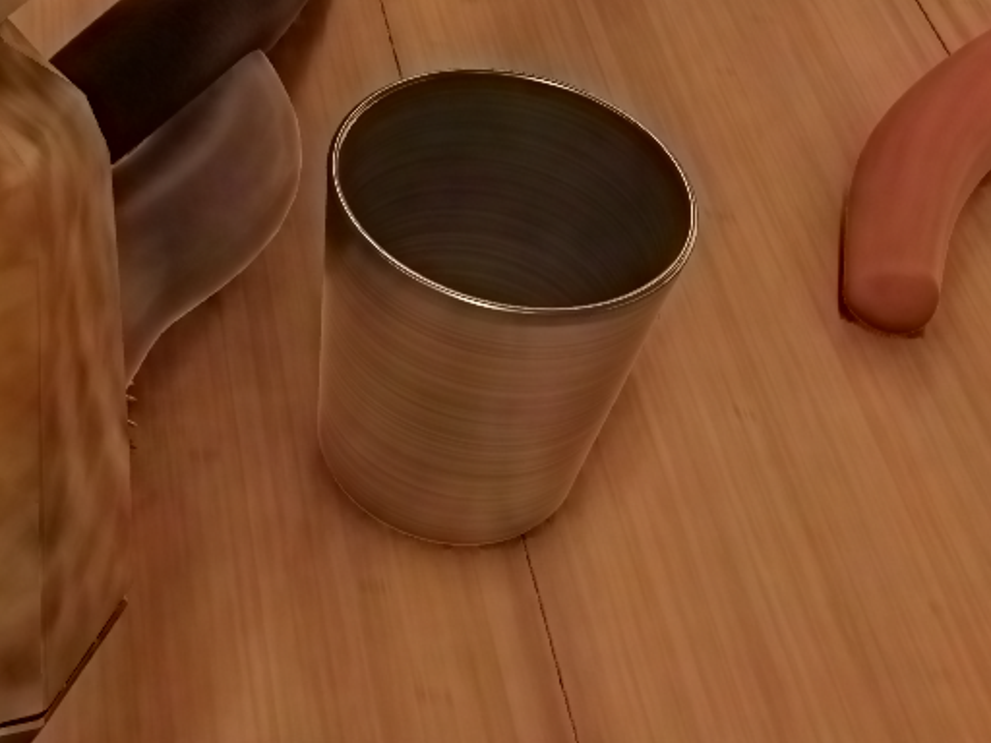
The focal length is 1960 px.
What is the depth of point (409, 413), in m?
0.352
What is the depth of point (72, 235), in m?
0.191
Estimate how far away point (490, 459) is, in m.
0.355
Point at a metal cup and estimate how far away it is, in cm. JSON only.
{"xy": [438, 358], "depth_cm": 33.7}
